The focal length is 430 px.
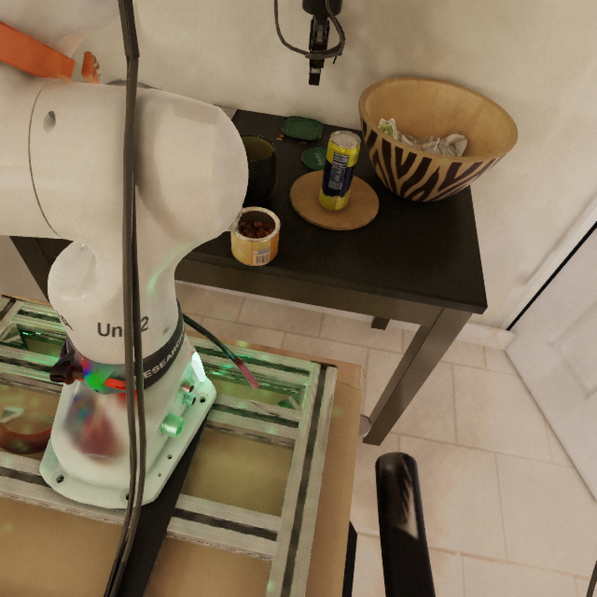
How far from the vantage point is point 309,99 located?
103.5 centimetres

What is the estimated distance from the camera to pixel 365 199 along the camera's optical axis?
0.89 metres

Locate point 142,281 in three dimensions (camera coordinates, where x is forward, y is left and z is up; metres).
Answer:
(0.345, 0.124, 0.014)

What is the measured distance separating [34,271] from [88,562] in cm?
63.8

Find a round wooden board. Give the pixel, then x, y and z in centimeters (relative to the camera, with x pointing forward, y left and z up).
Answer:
[359,206], at (87.7, -12.3, 18.6)

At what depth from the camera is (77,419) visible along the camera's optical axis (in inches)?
17.74

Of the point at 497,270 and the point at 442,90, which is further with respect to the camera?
the point at 497,270

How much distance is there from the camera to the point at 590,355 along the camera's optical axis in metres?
1.26

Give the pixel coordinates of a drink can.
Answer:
(332, 179)

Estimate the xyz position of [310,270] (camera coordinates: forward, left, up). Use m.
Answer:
(0.766, -0.021, 0.049)

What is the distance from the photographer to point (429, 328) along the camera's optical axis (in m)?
0.86

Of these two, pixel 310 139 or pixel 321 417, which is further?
pixel 310 139

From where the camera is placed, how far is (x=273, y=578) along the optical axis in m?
0.45

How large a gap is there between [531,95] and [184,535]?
1.05 meters

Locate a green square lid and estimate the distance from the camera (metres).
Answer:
[308, 129], 1.048 metres

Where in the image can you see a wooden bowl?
(441, 112)

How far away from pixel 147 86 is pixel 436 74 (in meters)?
0.69

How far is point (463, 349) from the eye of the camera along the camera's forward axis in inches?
63.12

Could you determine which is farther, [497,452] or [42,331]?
[497,452]

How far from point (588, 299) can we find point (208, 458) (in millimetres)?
1173

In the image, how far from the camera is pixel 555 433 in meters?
1.43
